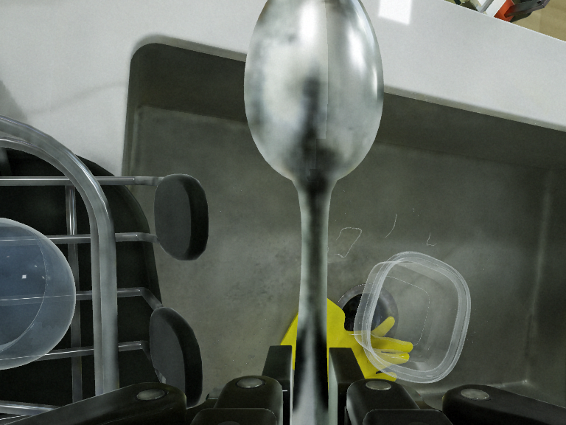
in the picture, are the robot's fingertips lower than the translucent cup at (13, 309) Yes.
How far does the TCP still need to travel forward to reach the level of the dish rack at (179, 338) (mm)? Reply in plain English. Along the tool axis, the dish rack at (179, 338) sits beyond the tool tip by 40 mm.
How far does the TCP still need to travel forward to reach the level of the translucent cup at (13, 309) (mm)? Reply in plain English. Along the tool axis, the translucent cup at (13, 309) sits beyond the tool tip by 38 mm.
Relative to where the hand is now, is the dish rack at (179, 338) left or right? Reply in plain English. The side of the gripper that the dish rack at (179, 338) is on is the left.
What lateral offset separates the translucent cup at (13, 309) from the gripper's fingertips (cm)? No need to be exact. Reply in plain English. The arm's lateral step to align the jaws with the translucent cup at (13, 309) is 12 cm to the left.
